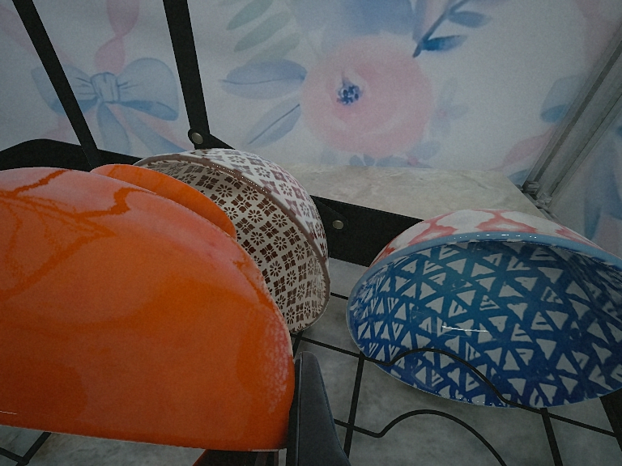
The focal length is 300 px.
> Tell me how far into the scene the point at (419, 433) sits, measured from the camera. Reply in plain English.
The distance from the camera to the point at (419, 433) is 162 millimeters.
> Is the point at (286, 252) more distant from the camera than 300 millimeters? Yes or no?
no
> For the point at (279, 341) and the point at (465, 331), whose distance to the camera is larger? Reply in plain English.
Looking at the point at (279, 341) and the point at (465, 331), the one further back is the point at (465, 331).
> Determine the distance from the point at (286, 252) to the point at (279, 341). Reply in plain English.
Taking depth into account, the point at (286, 252) and the point at (279, 341) are 134 millimeters apart.
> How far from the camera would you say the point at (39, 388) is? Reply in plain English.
From where the picture was taken, the point at (39, 388) is about 32 millimeters away.
